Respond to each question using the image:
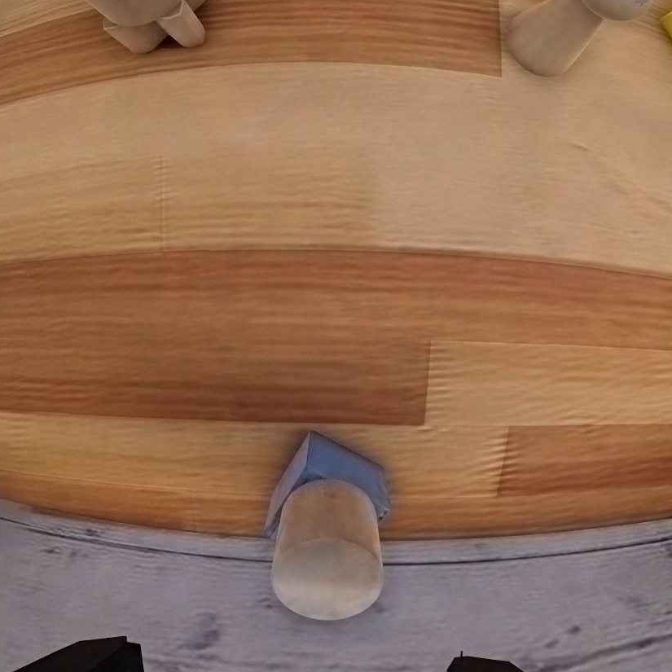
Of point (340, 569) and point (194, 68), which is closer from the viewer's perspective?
point (340, 569)

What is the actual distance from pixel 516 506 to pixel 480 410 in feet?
0.151

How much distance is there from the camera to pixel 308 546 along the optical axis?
10.5 centimetres

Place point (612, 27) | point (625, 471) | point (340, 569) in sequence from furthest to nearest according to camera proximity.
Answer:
point (625, 471) > point (612, 27) > point (340, 569)

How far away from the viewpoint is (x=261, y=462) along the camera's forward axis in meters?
0.165

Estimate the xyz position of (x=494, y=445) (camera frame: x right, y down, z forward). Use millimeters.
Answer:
(58, 39, 164)

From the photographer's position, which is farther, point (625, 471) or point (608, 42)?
point (625, 471)

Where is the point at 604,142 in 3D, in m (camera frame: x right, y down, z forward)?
(0.092, -0.069, 0.139)

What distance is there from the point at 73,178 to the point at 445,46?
131 mm

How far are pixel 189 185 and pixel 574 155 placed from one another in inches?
5.02

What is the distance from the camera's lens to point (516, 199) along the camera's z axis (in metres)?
0.145

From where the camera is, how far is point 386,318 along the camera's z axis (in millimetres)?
154

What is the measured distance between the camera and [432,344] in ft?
0.510

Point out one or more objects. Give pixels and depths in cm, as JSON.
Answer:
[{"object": "cylinder", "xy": [309, 579], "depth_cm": 10.7}]

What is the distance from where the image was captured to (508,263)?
0.490ft

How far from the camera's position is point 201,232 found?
147 mm

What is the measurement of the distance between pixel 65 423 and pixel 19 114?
0.392 feet

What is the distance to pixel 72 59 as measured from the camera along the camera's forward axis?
13.2 centimetres
